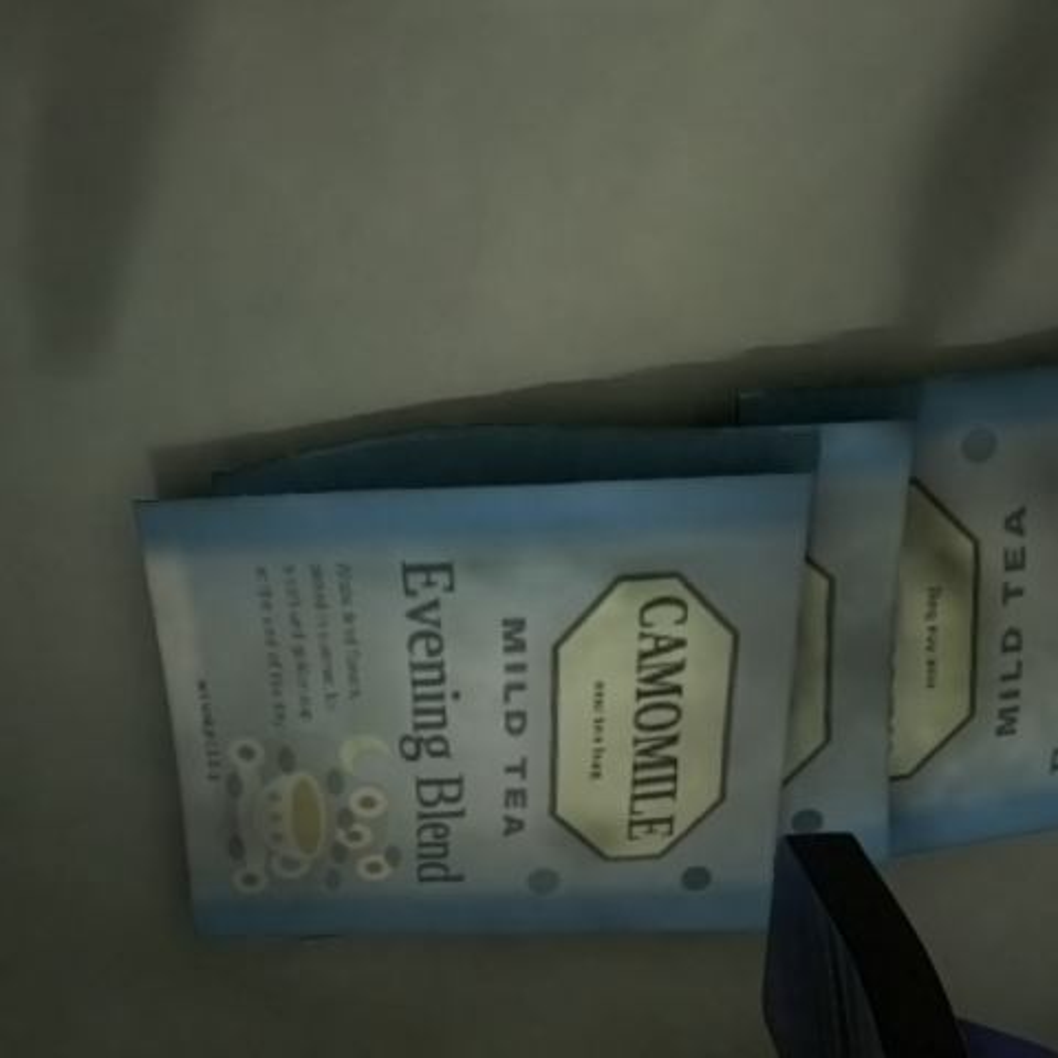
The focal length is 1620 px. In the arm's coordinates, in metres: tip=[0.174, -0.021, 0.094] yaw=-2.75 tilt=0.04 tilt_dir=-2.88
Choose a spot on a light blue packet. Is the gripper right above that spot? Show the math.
Light blue packet: pixel (344, 651)
Where the gripper would land: (333, 732)
Error right in the image ~ 0.001 m
Error up in the image ~ 0.010 m
Image right, in the arm's axes = (cos(yaw), sin(yaw)) = (cos(-2.75), sin(-2.75)) = (-0.924, -0.382)
Image up, in the arm's axes = (-sin(yaw), cos(yaw)) = (0.382, -0.924)
Move = error right * image right + error up * image up = 0.001 * (-0.924, -0.382) + 0.010 * (0.382, -0.924) = (0.003, -0.010) m
Goal = tip + move = (0.174, -0.021) + (0.003, -0.010) = (0.177, -0.031) m
Distance to move = sqrt(0.003**2 + (-0.010)**2) = 0.010 m
Lined up (within 0.02 m)? 0.010 < 0.02, so yes
